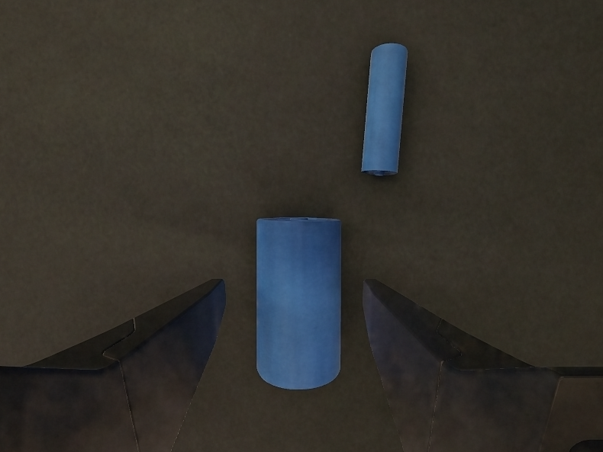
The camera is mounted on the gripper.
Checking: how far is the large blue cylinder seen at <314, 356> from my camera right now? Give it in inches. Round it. approx. 4 inches
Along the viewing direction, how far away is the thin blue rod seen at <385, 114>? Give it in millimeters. approx. 113 millimeters
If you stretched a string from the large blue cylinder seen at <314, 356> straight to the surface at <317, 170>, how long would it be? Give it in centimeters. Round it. approx. 7 centimeters
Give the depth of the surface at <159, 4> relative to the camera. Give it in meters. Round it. approx. 0.13 meters
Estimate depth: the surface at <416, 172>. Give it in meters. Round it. approx. 0.13 meters
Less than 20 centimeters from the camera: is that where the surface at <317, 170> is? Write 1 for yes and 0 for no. 1
